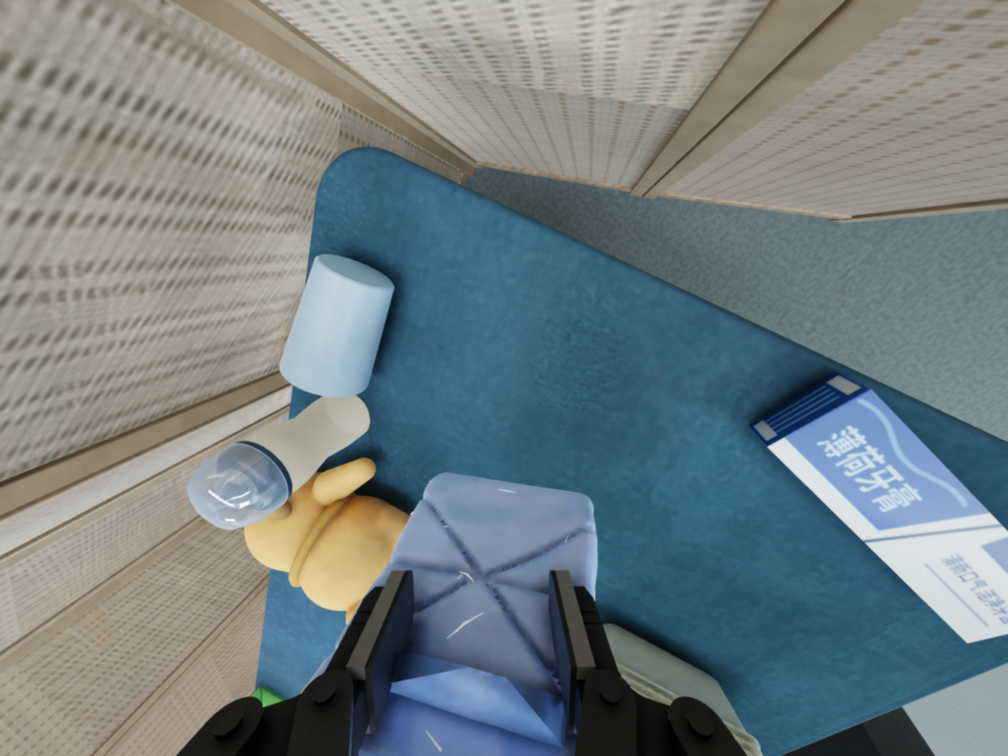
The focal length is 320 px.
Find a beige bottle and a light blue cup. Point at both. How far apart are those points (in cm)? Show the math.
Beige bottle: at (281, 463), depth ≈ 24.1 cm
Light blue cup: at (333, 315), depth ≈ 23.6 cm
Gap across the image ≈ 11.6 cm
Depth gap = 24.1 − 23.6 = 0.5 cm
Straight-line distance = √(gap across the image² + depth gap²) = √(11.6² + 0.5²) = 11.6 cm
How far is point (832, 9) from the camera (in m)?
0.166
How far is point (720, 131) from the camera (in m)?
0.339
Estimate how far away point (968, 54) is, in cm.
19.2
